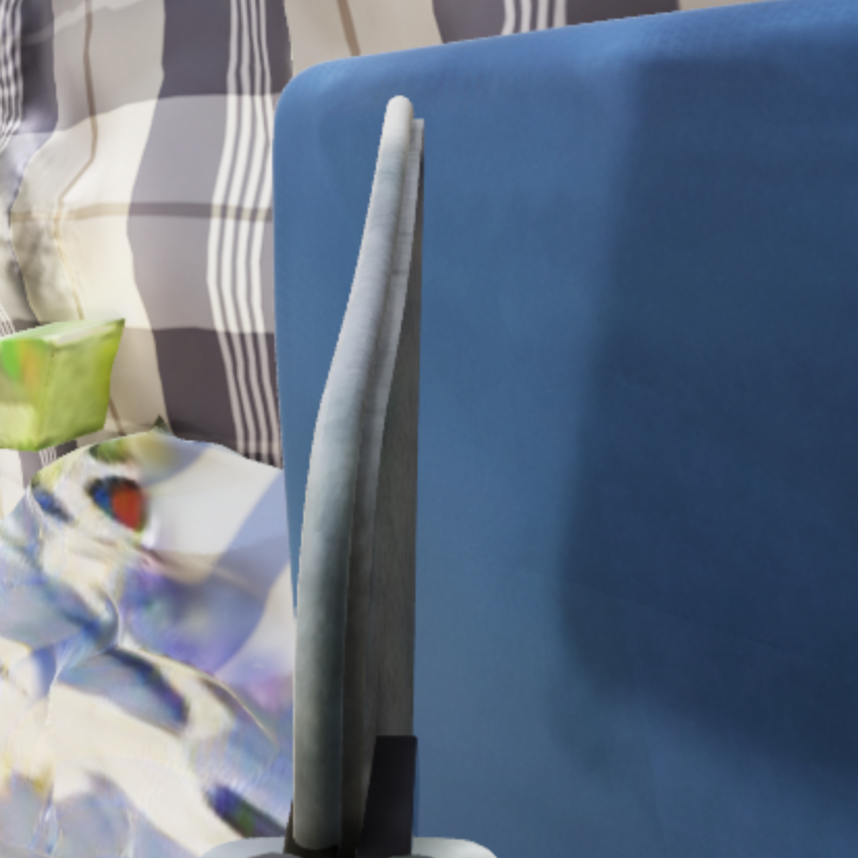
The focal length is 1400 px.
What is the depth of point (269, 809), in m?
0.85
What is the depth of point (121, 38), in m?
0.95
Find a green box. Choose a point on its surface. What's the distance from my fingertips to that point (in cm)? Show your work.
Where the fingertips would meet: pixel (359, 796), depth ≈ 21.7 cm
Green box: pixel (21, 385), depth ≈ 96.0 cm
Forward = object depth - fingertip depth = 96.0 - 21.7 = 74.3 cm
Right of the fingertips ≈ -26.2 cm
Down from the fingertips ≈ -7.8 cm
Distance = √(forward² + right² + down²) = √(74.3² + (-26.2)² + (-7.8)²) = 79.2 cm
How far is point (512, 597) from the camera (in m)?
0.48
